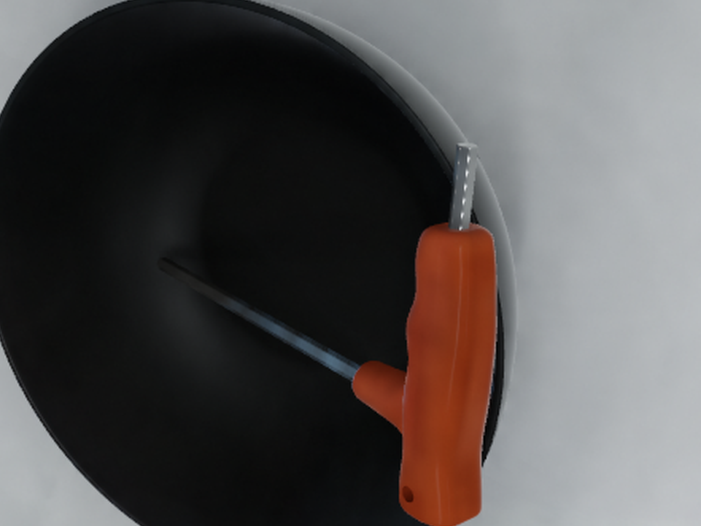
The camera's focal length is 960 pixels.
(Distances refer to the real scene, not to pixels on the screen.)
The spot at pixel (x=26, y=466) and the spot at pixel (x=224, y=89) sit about 0.172m from each other.
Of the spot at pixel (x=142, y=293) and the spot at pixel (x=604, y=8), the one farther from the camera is the spot at pixel (x=142, y=293).
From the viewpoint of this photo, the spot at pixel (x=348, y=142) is 0.302m away.
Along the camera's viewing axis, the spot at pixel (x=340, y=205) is 0.309m out.
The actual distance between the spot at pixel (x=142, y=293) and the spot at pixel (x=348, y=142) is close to 0.095m.
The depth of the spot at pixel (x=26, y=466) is 0.369m.
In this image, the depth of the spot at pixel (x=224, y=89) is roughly 0.306m.
